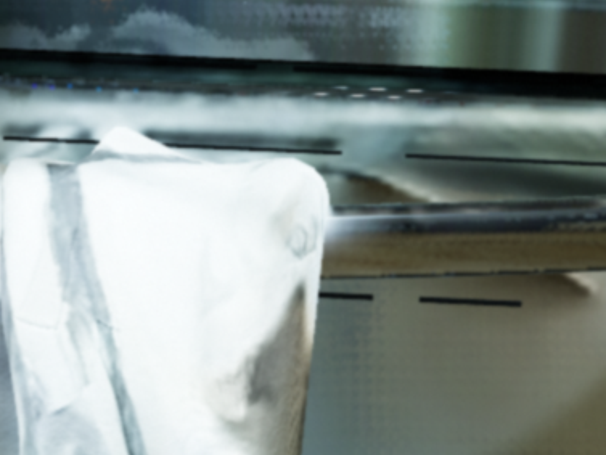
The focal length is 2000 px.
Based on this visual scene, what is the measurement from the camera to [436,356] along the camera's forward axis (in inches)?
31.54

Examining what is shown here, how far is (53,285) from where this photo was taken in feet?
2.160

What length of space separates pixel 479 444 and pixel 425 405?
0.095 ft

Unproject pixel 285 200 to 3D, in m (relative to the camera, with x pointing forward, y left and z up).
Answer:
(0.682, 0.006, 0.009)

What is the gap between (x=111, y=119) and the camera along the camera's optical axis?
29.74 inches

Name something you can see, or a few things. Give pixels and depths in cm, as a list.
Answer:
- white striped towel [94, 307]: 65.6 cm

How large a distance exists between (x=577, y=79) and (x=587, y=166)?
33 millimetres

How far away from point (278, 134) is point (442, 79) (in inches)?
2.57

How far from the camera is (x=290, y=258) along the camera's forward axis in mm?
674

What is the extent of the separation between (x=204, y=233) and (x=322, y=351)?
0.141 meters

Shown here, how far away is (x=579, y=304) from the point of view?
2.595 feet

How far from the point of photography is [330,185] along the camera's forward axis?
76.8cm

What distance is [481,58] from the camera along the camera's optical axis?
74.4 centimetres

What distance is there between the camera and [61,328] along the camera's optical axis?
0.657 m

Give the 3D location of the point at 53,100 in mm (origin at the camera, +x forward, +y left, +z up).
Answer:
(752, 94, 48)
